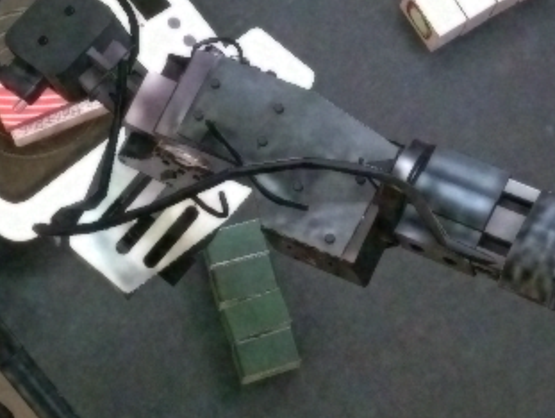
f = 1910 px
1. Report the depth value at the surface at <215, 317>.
The camera is separated from the surface at <215, 317> by 117.5 cm.
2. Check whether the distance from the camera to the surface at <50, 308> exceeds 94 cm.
Yep.
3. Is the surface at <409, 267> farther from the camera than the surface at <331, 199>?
Yep.
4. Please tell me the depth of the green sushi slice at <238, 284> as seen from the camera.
Measured from the camera, the green sushi slice at <238, 284> is 114.2 cm away.
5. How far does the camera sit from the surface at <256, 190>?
The range from the camera to the surface at <256, 190> is 82.6 cm.
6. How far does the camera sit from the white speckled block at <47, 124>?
Seen from the camera, the white speckled block at <47, 124> lies at a depth of 113.9 cm.
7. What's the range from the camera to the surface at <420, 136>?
Looking through the camera, the surface at <420, 136> is about 120.6 cm away.
